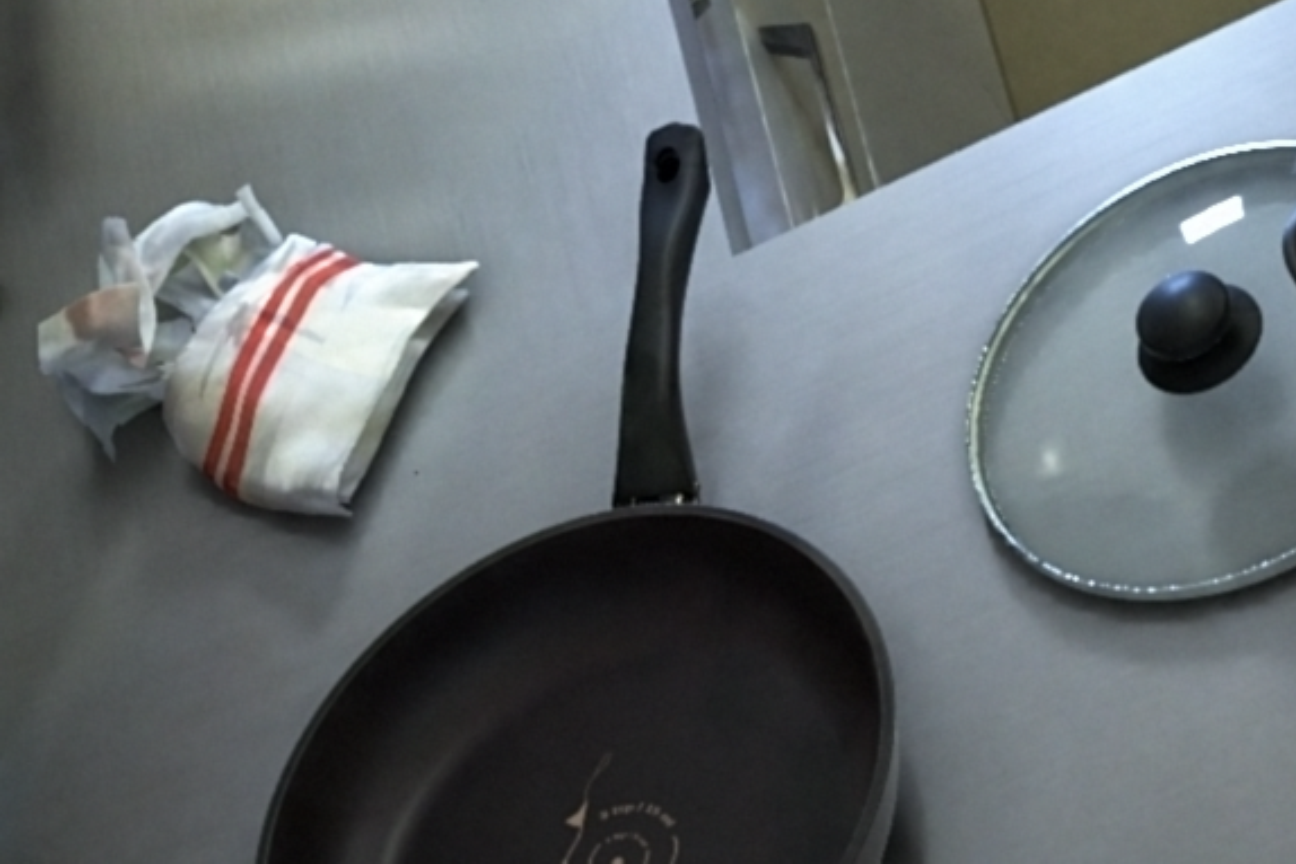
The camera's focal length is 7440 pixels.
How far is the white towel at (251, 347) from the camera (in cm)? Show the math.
True size ~ 15.4 cm
Endpoints: (92, 293), (399, 397)
Size in the image = sqrt((399 - 92)**2 + (397 - 293)**2) = 324 px
Depth = focal length * true size / size in the image = 7440 * 15.4 / 324 = 353.6 cm
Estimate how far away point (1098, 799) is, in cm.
323.1
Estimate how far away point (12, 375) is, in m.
3.674
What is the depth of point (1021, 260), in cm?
345.1
